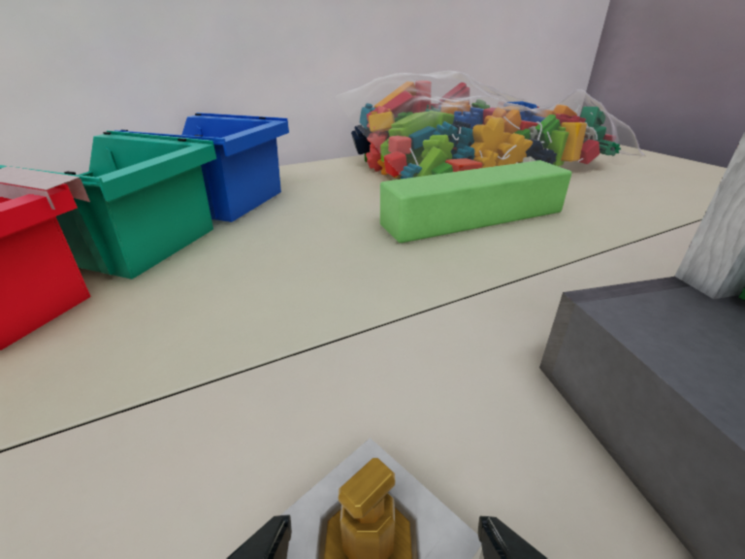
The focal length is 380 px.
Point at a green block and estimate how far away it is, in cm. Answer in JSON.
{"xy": [506, 201], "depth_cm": 35.8}
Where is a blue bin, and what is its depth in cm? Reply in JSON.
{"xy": [242, 159], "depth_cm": 37.1}
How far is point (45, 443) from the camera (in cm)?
17.3
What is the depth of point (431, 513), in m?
0.123
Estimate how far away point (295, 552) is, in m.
0.114
